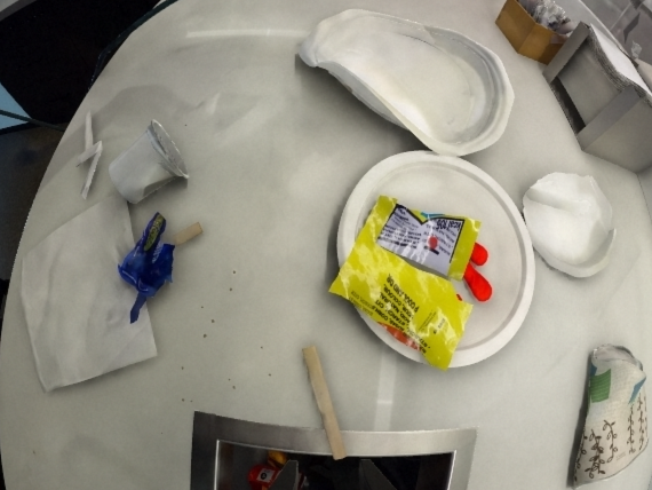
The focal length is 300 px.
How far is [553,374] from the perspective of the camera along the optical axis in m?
0.180

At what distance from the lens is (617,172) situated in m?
0.270

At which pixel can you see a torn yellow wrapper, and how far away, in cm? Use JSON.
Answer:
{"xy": [408, 301], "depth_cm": 16.6}

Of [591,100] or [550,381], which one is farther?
[591,100]

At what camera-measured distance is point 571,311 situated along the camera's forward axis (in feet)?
0.652

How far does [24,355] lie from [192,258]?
0.177 m

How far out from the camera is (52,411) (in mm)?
135

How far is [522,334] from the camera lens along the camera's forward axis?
189 mm

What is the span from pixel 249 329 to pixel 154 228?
9.3 centimetres

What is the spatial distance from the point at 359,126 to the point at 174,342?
0.209 m

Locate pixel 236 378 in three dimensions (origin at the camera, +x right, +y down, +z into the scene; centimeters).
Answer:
(-5.4, 8.0, 16.4)

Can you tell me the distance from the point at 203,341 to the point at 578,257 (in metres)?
0.318

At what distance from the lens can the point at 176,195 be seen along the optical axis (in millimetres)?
199

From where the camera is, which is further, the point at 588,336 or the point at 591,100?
the point at 591,100

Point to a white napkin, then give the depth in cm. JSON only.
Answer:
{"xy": [73, 340], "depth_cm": 15.1}

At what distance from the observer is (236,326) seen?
17.5cm

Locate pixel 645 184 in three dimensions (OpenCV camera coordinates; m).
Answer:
(0.476, -0.095, 0.264)

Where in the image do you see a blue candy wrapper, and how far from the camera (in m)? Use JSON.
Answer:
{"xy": [141, 260], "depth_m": 0.169}

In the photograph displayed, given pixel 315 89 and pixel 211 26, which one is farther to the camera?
pixel 211 26

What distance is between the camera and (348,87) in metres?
0.214
